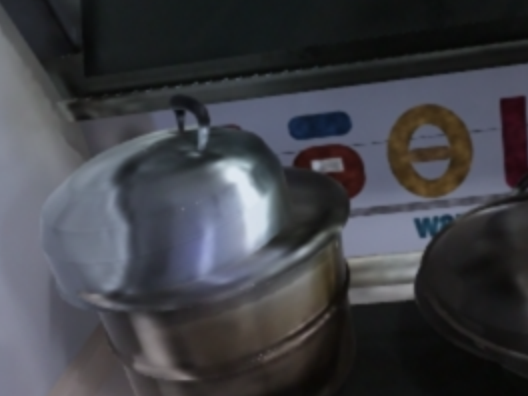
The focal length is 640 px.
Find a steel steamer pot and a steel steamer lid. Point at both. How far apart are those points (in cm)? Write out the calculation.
Steel steamer pot: at (213, 387), depth ~ 65.7 cm
Steel steamer lid: at (145, 219), depth ~ 60.6 cm
Offset across the image ~ 18.6 cm
Depth offset = 65.7 - 60.6 = 5.1 cm
Total distance = sqrt(offset across the image**2 + depth offset**2) = sqrt(18.6**2 + 5.1**2) = 19.3 cm
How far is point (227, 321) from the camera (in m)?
0.623
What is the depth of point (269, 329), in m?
0.646
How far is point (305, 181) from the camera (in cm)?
81.2
